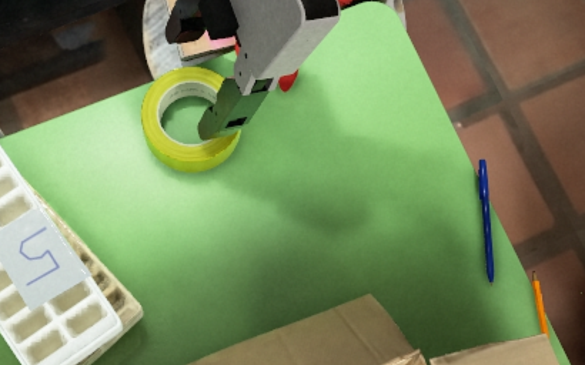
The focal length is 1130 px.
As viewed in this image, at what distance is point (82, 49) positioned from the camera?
6.702ft

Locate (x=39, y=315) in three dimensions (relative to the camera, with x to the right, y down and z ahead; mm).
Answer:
(-252, 133, 1126)

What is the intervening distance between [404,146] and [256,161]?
0.17 meters

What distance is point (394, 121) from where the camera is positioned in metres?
1.31

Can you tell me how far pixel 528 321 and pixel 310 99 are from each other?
0.35 metres

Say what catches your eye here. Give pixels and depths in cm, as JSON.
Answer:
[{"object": "yellow tape roll", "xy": [167, 93], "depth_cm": 125.8}]

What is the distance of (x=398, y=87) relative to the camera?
52.05 inches

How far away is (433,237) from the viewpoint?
1.28 m

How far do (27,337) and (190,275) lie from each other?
0.20 metres

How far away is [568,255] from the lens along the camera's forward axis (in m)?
2.00

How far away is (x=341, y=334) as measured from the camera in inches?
44.62

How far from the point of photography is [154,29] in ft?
4.49

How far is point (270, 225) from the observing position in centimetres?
126.7

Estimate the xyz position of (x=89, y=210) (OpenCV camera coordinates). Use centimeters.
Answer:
(-22.6, 3.1, 125.7)

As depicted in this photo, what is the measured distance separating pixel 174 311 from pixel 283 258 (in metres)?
0.13

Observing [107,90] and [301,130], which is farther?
[107,90]
